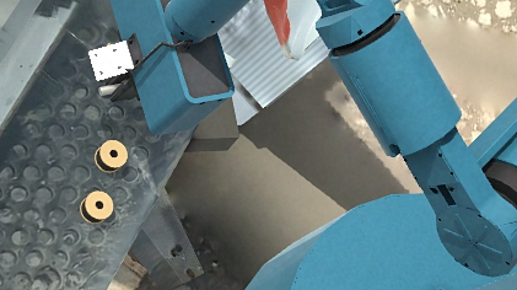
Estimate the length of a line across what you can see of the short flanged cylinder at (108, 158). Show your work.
Actual span: about 3.0 cm
Endpoints: (99, 168), (122, 145)
Apparent span = sqrt((122 - 99)^2 + (168 - 145)^2) = 33 px
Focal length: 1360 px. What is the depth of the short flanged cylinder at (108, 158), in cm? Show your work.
Distance from the camera = focal length * actual span / apparent span = 1360 * 3.0 / 33 = 123.6 cm
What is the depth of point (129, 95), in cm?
125.0
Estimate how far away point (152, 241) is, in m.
2.21
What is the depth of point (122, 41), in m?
1.20
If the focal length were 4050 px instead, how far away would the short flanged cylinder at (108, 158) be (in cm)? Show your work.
Distance from the camera = focal length * actual span / apparent span = 4050 * 3.0 / 33 = 368.2 cm
